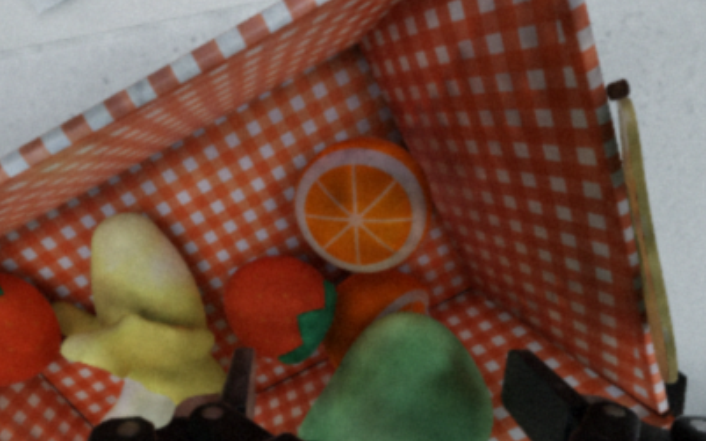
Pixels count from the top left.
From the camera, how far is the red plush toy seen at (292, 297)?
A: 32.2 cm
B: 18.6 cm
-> B
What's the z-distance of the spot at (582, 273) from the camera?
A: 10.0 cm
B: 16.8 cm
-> B
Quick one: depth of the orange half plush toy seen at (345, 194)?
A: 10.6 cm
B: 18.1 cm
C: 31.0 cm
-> B
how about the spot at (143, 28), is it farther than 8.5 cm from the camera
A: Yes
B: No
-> A
